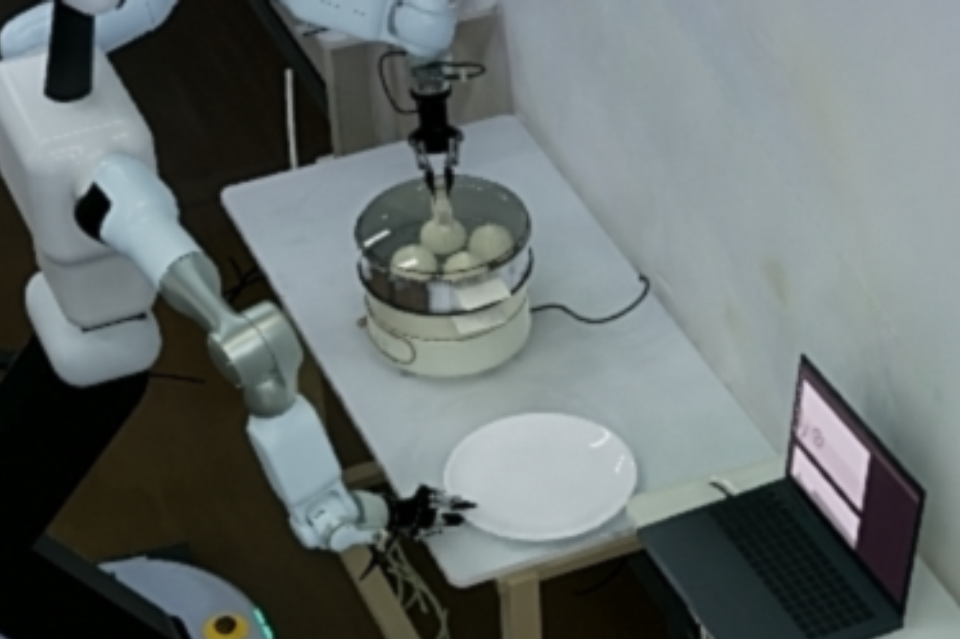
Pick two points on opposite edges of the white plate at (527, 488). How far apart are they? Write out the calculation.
Actual size ≈ 30.9 cm
Edges: (444, 477), (635, 477)
Apparent size = 635 - 444 = 191 px
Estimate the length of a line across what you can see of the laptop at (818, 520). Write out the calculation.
Actual size ≈ 36.8 cm
Edges: (702, 623), (893, 455)
Apparent size = sqrt((893 - 702)^2 + (623 - 455)^2) = 254 px
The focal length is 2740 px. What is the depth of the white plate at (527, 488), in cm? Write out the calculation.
Distance from the camera = focal length * actual size / apparent size = 2740 * 30.9 / 191 = 443.3 cm
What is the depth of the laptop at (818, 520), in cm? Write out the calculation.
Distance from the camera = focal length * actual size / apparent size = 2740 * 36.8 / 254 = 397.0 cm
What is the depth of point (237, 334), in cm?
388.7
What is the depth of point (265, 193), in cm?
508.1
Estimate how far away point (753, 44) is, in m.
4.135
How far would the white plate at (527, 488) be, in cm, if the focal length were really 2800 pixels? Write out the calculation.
Distance from the camera = focal length * actual size / apparent size = 2800 * 30.9 / 191 = 453.0 cm
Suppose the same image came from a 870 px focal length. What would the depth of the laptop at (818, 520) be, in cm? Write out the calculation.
Distance from the camera = focal length * actual size / apparent size = 870 * 36.8 / 254 = 126.0 cm
